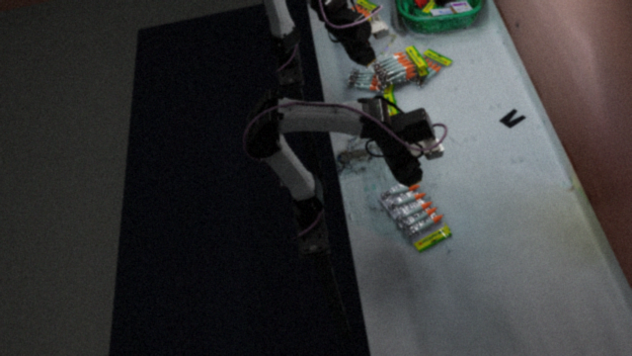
Any idea how far the green plastic basket at (404,8) is from the bagged jig pack at (435,60)? Measure in m. Leave out the unit. 0.29
Which one is closer to the lens, the bagged jig pack at (435,60) or point (402,249), in this image? point (402,249)
How far apart are point (430,267) and point (356,242) in real space, point to point? Measure in m. Leave out the unit. 0.20
Looking at this photo, what's the depth of point (356,242)? Measure in m. Leave out the unit. 1.60
Would point (430,267) be more than 0.9 meters from the camera in this shot? (Y/N) Y
